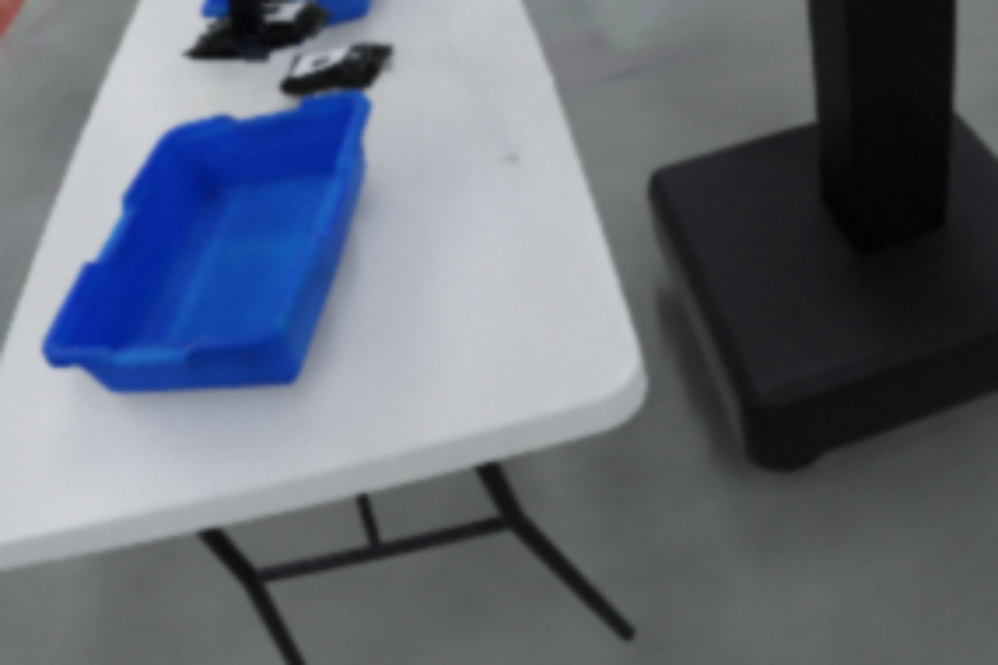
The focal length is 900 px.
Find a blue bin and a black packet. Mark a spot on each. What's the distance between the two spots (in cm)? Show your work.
Blue bin: at (232, 292), depth ~ 79.3 cm
Black packet: at (362, 57), depth ~ 100.3 cm
Difference across the image ~ 28.2 cm
Depth difference = 100.3 - 79.3 = 21.0 cm
Total distance = sqrt(difference across the image**2 + depth difference**2) = sqrt(28.2**2 + 21.0**2) = 35.2 cm
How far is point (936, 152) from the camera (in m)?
1.145
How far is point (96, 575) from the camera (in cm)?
155.5
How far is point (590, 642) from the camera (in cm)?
123.6
